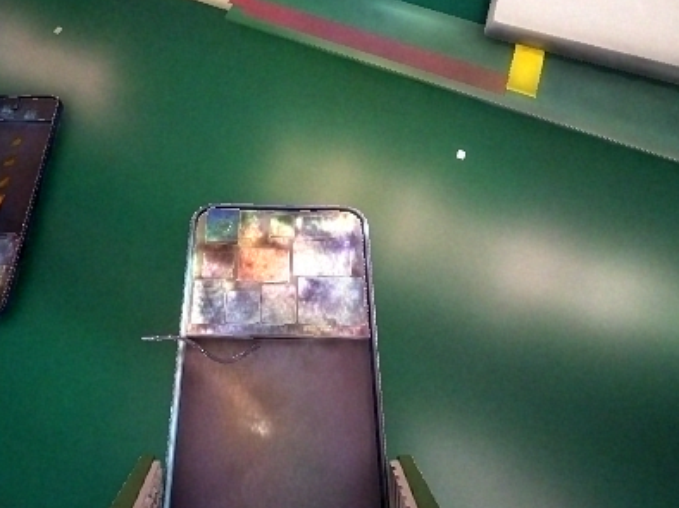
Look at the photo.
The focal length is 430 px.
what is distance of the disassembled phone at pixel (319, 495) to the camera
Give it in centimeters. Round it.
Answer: roughly 15 cm
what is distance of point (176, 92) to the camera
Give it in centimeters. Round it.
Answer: roughly 31 cm
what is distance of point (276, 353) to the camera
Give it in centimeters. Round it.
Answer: roughly 17 cm
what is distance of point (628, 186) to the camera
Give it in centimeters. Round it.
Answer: roughly 33 cm
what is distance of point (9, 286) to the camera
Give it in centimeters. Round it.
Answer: roughly 24 cm
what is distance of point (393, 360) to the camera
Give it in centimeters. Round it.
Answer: roughly 27 cm
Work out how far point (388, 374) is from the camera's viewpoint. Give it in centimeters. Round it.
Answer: roughly 27 cm
